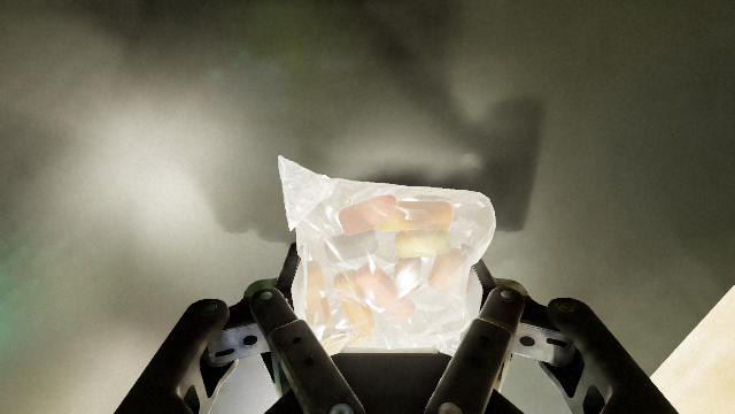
**Question:** Estimate the camera's range to the surface at column 401, row 161. Use a full sentence.
**Answer:** In this image, the depth of the surface at column 401, row 161 is roughly 157 mm.

**Question:** How far back from the lens is the surface at column 234, row 70? Use a full sentence.
**Answer:** Measured from the camera, the surface at column 234, row 70 is 141 mm away.

**Question:** Measure how far the surface at column 234, row 70 and the surface at column 664, row 85 are from each other. Use a full sentence.
**Answer:** Taking depth into account, the surface at column 234, row 70 and the surface at column 664, row 85 are 170 mm apart.

**Question:** depth check: the surface at column 559, row 282 vs the surface at column 249, row 139, which is farther
Use a full sentence.
**Answer:** Between the surface at column 249, row 139 and the surface at column 559, row 282, the one that lies farther from the camera is the surface at column 559, row 282.

**Question:** camera to the surface at column 265, row 234 distance pls
Use a full sentence.
**Answer:** Measured from the camera, the surface at column 265, row 234 is 173 mm away.

**Question:** Tell me the distance from the viewpoint to the surface at column 664, row 85. Use a full sentence.
**Answer:** Along the camera's viewing axis, the surface at column 664, row 85 is 144 mm out.

**Question:** What distance separates the surface at column 549, row 281 from the camera? Use a full sentence.
**Answer:** From the lens, the surface at column 549, row 281 is about 184 mm away.

